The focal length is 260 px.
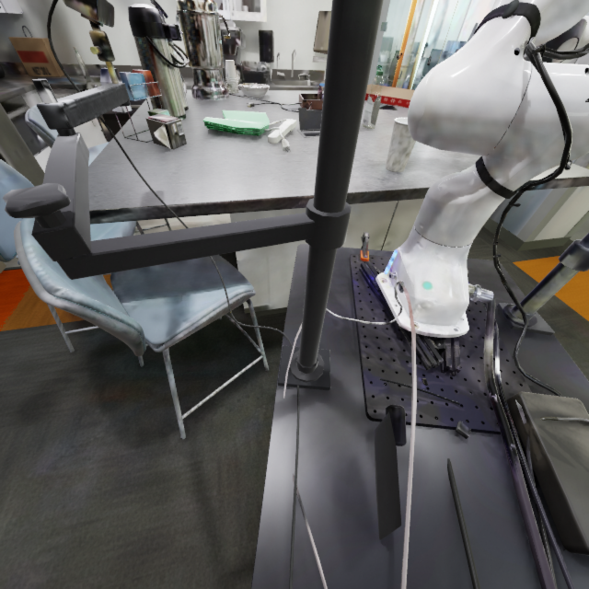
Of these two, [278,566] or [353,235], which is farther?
[353,235]

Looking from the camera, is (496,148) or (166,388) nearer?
(496,148)

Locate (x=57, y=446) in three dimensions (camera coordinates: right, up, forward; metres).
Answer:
(-1.036, -0.666, 1.129)

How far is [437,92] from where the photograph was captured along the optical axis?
0.346 meters

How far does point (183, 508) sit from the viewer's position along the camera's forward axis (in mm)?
1002

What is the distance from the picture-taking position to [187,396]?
4.279ft

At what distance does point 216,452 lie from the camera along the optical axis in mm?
1138

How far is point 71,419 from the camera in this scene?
1209mm

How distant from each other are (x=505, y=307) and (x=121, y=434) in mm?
1524

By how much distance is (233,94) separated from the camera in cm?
177.2

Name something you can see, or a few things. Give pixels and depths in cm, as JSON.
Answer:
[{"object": "clear plastic bottle", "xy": [375, 86], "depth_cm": 118.9}, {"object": "paper cup", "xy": [396, 151], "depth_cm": 86.0}, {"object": "coffee urn", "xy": [205, 63], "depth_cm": 151.5}]

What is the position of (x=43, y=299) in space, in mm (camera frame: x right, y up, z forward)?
(-526, -11, 542)

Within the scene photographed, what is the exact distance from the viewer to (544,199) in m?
2.070

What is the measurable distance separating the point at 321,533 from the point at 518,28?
66.7 centimetres

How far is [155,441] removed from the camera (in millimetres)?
1159

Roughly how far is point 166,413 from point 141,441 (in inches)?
5.44

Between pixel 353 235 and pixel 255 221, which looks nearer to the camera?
pixel 255 221

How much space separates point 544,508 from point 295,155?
3.618ft
